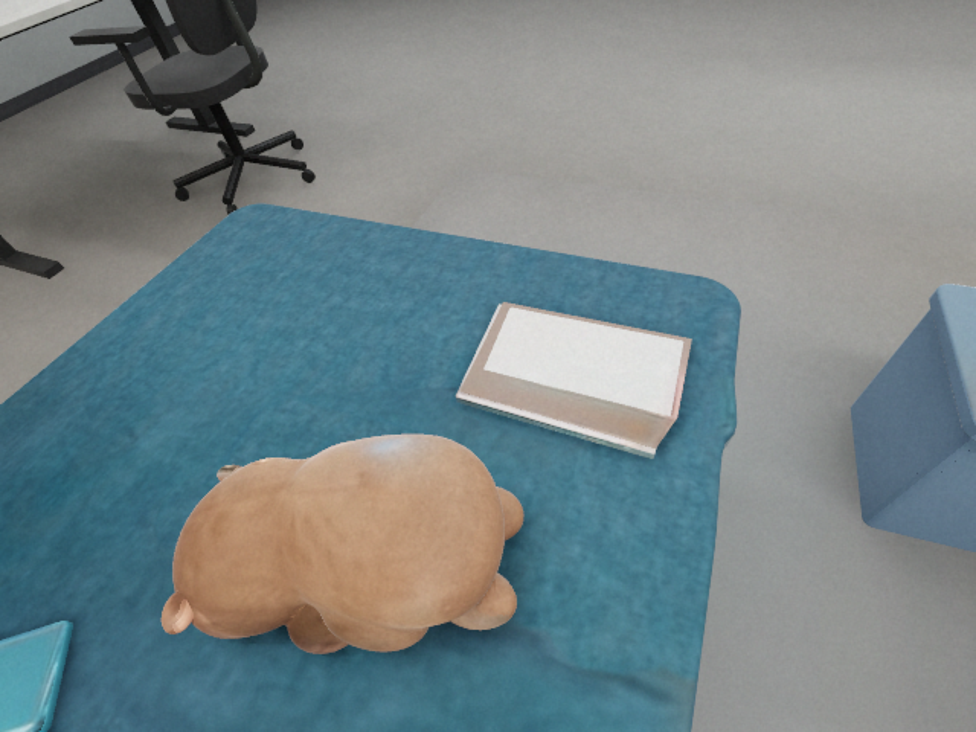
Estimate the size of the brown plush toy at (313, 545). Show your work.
Actual size ≈ 21.0 cm
Edge pixels: (174, 552), (510, 537)
Size in the image = sqrt((510 - 174)^2 + (552 - 537)^2) = 336 px
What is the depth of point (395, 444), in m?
0.31
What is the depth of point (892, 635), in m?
0.91
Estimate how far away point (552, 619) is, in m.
0.34
